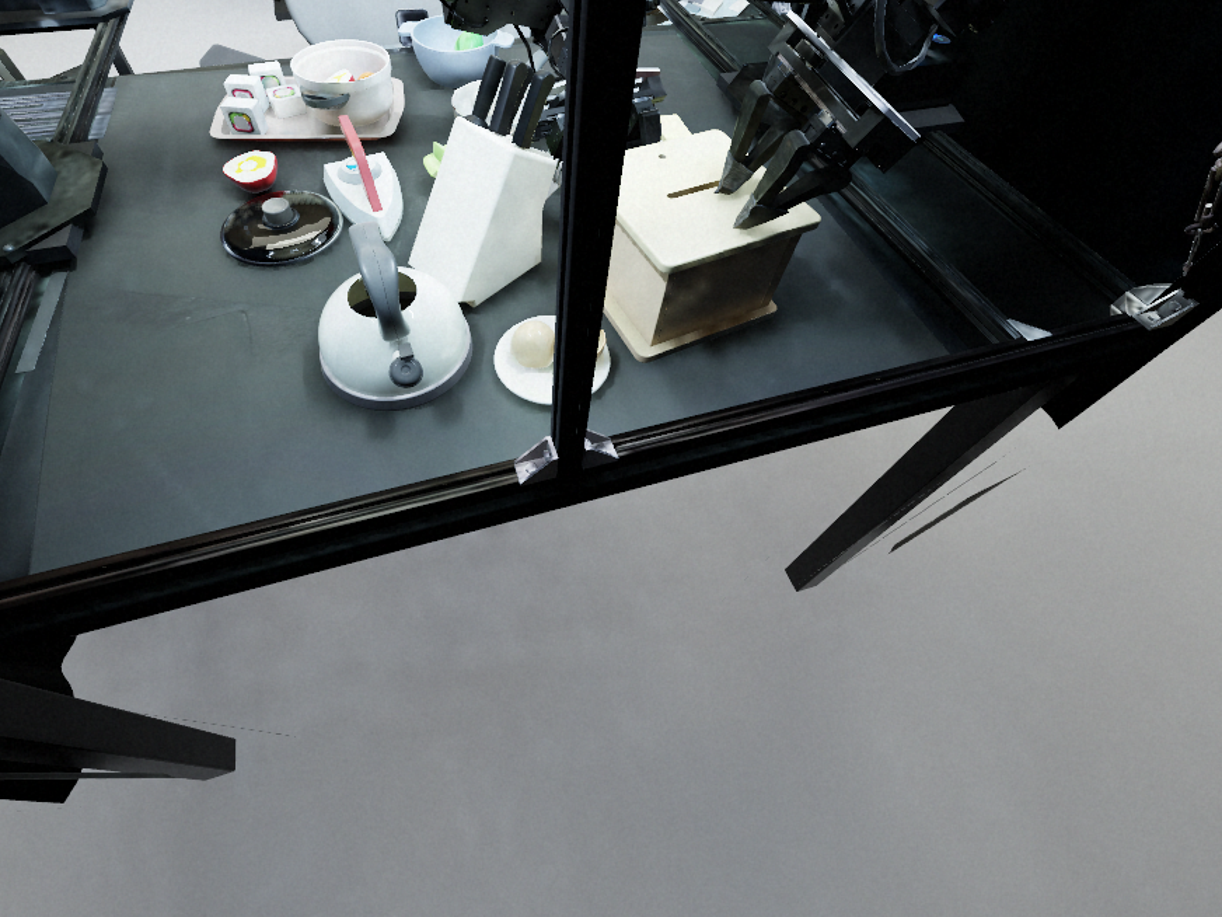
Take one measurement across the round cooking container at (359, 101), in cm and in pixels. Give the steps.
Actual size ≈ 10.7 cm
Edges: (300, 88), (390, 78)
Size in pixels = sqrt((390 - 300)^2 + (88 - 78)^2) = 91 px
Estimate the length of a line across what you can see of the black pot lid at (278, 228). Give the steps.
Actual size ≈ 12.1 cm
Edges: (221, 243), (341, 213)
Size in pixels = sqrt((341 - 221)^2 + (243 - 213)^2) = 124 px
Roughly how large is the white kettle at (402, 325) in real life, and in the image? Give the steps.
Actual size ≈ 12.0 cm
Edges: (328, 301), (472, 348)
Size in pixels = sqrt((472 - 328)^2 + (348 - 301)^2) = 151 px
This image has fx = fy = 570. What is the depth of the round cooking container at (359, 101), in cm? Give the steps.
Depth = focal length * actual size / size in pixels = 570 * 10.7 / 91 = 67.0 cm
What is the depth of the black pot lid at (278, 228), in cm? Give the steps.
Depth = focal length * actual size / size in pixels = 570 * 12.1 / 124 = 55.6 cm
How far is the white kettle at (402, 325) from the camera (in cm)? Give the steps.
Depth = focal length * actual size / size in pixels = 570 * 12.0 / 151 = 45.3 cm
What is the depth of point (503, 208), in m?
0.483
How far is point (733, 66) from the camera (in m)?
0.811
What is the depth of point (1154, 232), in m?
0.547
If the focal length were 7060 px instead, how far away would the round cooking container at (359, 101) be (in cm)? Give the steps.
Depth = focal length * actual size / size in pixels = 7060 * 10.7 / 91 = 830.1 cm
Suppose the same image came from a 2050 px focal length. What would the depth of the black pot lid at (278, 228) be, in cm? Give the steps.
Depth = focal length * actual size / size in pixels = 2050 * 12.1 / 124 = 200.0 cm
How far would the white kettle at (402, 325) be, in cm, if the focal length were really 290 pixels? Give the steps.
Depth = focal length * actual size / size in pixels = 290 * 12.0 / 151 = 23.0 cm
